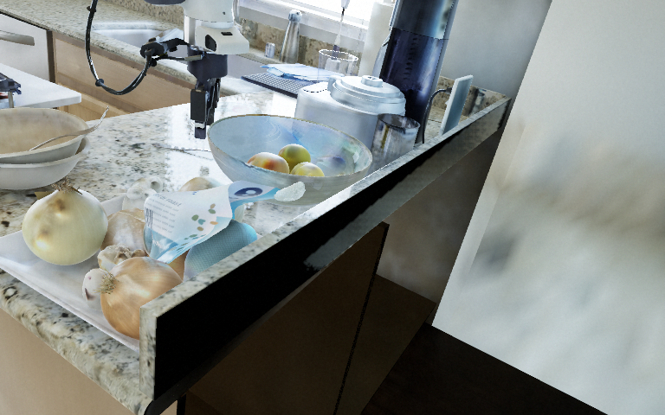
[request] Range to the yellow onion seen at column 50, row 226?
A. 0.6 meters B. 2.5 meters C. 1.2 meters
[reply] A.
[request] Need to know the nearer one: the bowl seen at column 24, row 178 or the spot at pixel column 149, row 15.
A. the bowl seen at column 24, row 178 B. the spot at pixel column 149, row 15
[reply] A.
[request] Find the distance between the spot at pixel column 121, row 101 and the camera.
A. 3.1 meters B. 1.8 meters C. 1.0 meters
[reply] B.
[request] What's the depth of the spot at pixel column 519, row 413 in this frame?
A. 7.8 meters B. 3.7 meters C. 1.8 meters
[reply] C.
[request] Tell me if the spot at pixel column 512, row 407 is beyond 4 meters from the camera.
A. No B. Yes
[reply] A.
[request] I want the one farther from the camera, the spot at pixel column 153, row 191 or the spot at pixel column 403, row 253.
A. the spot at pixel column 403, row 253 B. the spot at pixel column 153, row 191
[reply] A.
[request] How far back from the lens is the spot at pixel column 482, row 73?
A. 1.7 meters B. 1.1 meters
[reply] A.
